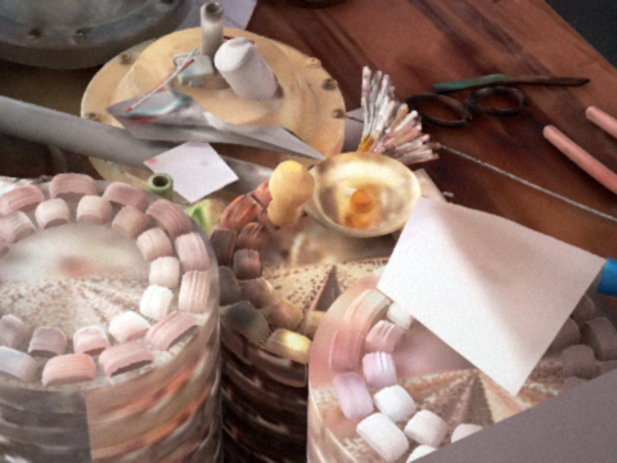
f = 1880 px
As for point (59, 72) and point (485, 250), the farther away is point (59, 72).
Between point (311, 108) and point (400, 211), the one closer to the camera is point (400, 211).
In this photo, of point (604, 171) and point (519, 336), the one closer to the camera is point (519, 336).
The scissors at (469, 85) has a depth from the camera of 54.0 in.
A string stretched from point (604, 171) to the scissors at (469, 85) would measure 5.2 in.
